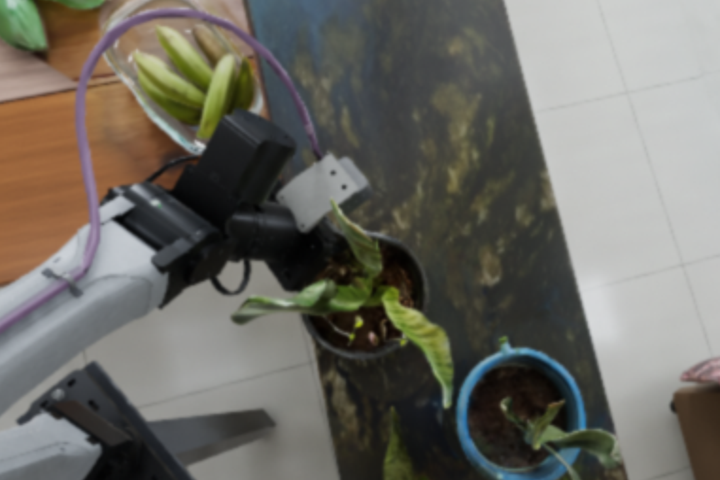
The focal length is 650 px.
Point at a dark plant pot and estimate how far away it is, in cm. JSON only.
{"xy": [386, 282], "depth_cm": 72.3}
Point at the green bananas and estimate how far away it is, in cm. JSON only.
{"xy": [186, 99], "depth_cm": 99.5}
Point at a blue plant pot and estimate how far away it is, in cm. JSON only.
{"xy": [499, 395], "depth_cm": 72.4}
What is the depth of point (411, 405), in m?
0.80
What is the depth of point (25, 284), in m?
0.40
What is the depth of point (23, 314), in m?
0.38
